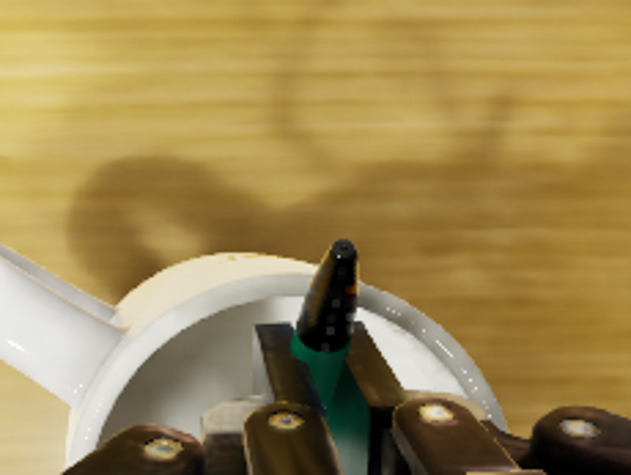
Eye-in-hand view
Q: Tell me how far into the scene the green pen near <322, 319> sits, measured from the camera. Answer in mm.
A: 142 millimeters or so.
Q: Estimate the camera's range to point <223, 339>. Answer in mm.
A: It's about 264 millimeters away.
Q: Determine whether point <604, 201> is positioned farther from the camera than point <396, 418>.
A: yes
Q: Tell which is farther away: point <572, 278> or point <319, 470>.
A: Looks like point <572, 278>.
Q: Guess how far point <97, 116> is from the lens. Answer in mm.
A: About 265 millimeters from the camera.
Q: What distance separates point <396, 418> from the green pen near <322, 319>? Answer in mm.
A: 21 millimeters
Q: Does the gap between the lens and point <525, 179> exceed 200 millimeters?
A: yes
